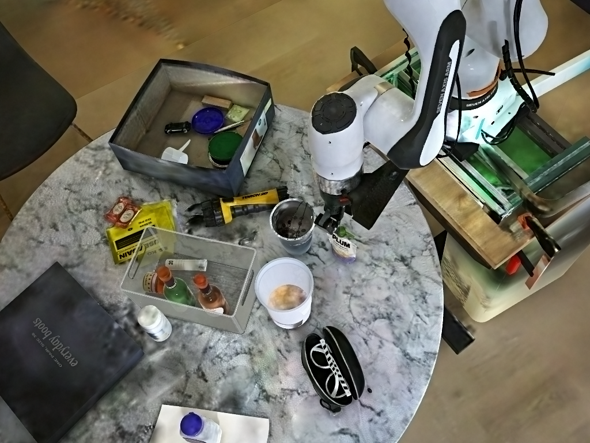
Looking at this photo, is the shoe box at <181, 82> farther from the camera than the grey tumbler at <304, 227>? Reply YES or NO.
YES.

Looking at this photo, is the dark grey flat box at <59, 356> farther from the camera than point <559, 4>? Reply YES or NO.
NO.

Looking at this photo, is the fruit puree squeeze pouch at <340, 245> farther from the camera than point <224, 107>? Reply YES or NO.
NO.

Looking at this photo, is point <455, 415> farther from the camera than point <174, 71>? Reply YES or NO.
YES.

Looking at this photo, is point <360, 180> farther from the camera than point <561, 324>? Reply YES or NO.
NO.

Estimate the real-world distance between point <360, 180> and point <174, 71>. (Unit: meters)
0.74

